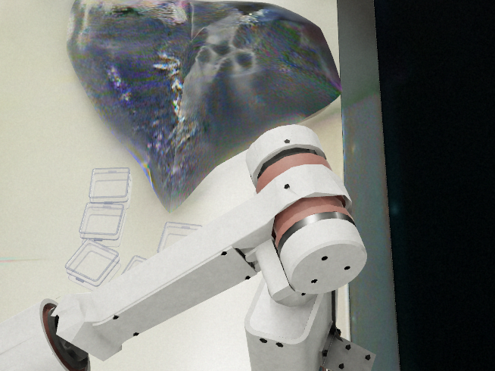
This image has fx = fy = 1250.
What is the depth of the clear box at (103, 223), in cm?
119.2
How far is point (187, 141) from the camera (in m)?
1.22
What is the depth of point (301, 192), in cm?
70.0
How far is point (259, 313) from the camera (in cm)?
82.2
